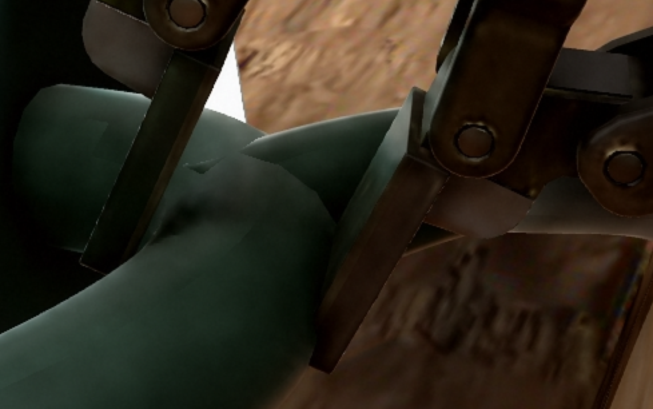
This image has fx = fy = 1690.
Question: Checking: how far is pixel <614, 182> from my camera right now?
Answer: 221 mm.

Question: distance from camera to pixel <325, 217>?
Answer: 250 mm.

Question: Calculate the distance from pixel <162, 270> to pixel <230, 114>.
Answer: 154 mm.

